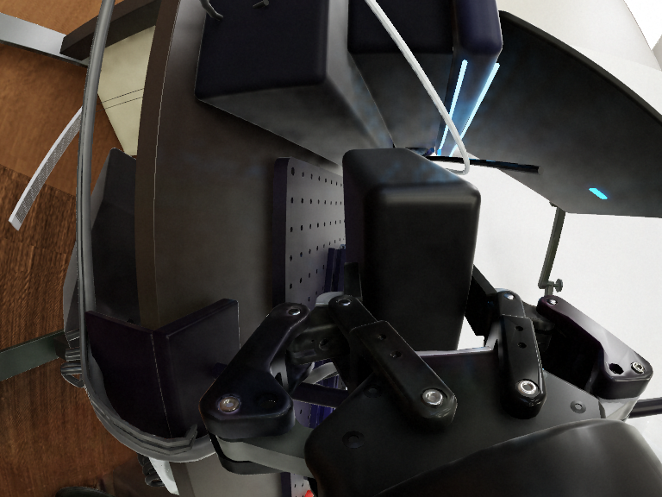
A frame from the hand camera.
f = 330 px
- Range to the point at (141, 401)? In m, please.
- Approximately 0.149 m.
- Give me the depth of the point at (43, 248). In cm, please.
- It's about 64.8 cm away.
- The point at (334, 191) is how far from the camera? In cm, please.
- It's roughly 42.1 cm from the lens.
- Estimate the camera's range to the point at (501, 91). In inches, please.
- I'd say 8.7 in.
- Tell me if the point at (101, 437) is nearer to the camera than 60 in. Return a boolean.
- true
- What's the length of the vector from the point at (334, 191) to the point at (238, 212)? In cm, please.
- Approximately 21.4 cm.
